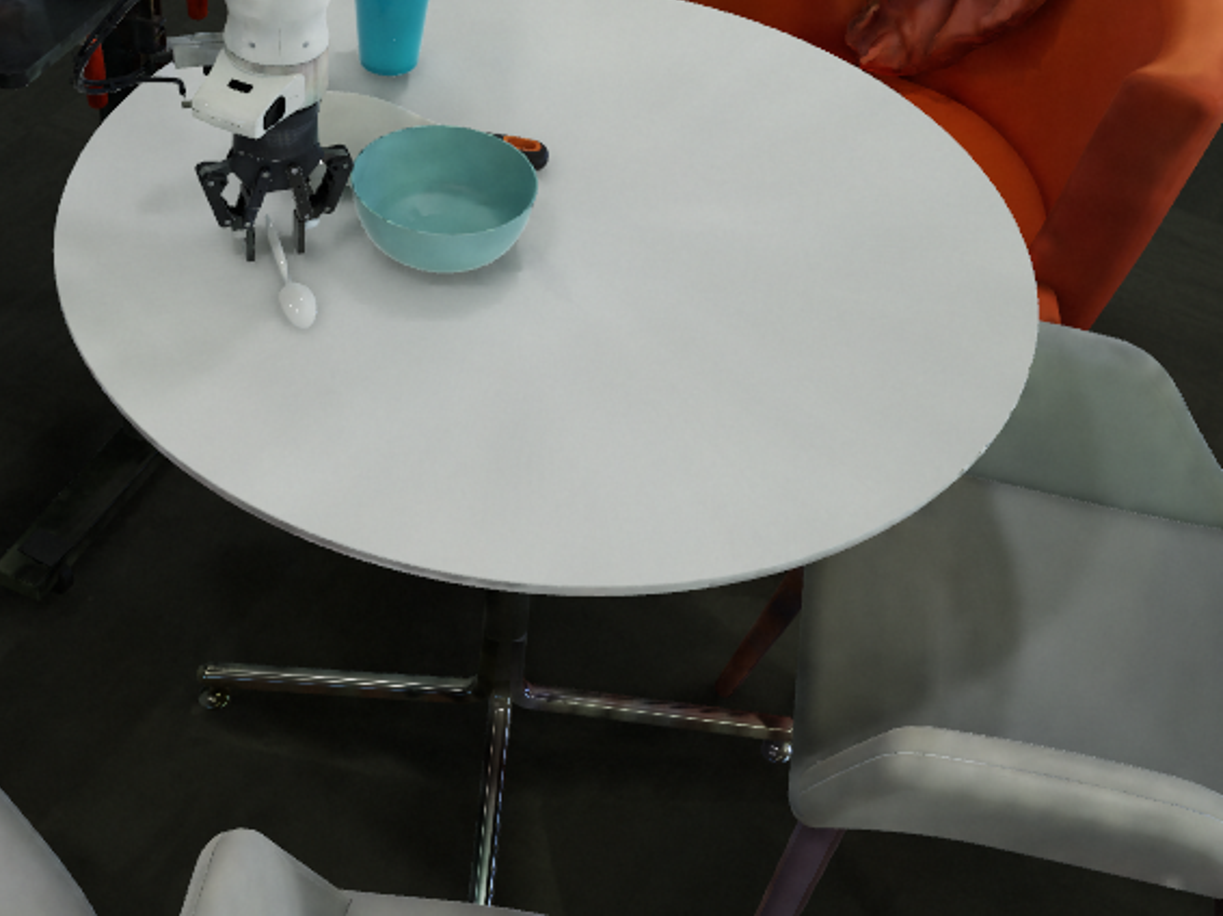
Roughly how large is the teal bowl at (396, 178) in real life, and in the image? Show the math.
Real span ~ 16.9 cm
Edge pixels: (354, 198), (535, 198)
Apparent span = 535 - 354 = 181 px
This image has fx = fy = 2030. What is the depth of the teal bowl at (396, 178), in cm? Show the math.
Depth = focal length * real span / apparent span = 2030 * 16.9 / 181 = 189.5 cm
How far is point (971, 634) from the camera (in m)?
1.91
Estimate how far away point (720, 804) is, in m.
2.30
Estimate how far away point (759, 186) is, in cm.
198.1
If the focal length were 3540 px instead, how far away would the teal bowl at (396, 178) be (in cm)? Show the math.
Depth = focal length * real span / apparent span = 3540 * 16.9 / 181 = 330.5 cm
